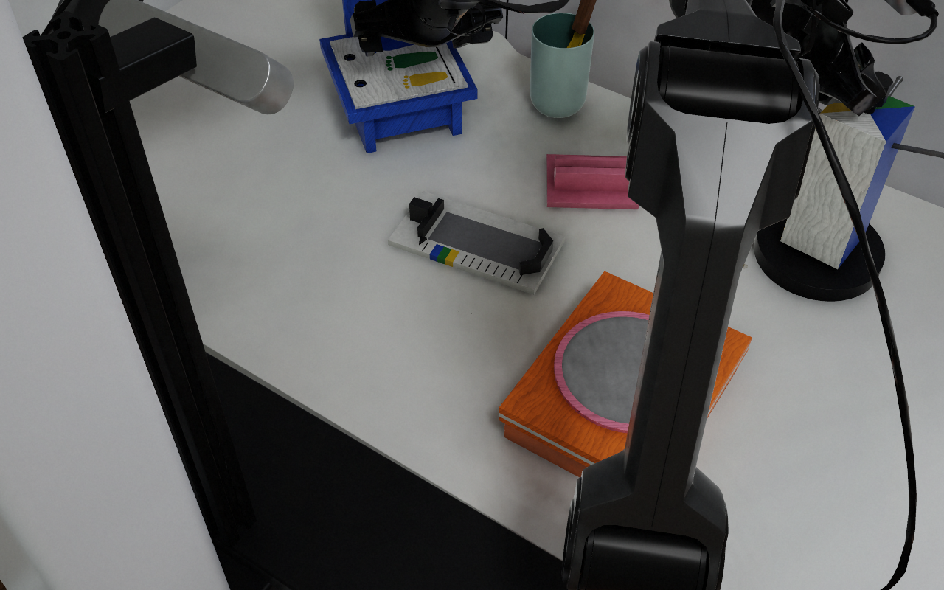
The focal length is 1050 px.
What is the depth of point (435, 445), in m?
0.949
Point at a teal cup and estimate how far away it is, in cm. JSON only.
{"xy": [562, 85], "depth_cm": 120.8}
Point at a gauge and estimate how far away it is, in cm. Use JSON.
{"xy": [496, 254], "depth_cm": 109.6}
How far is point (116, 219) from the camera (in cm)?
56.0
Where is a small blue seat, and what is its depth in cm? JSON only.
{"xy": [378, 116], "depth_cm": 117.5}
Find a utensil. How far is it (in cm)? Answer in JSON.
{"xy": [585, 17], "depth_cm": 119.0}
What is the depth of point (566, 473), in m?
0.929
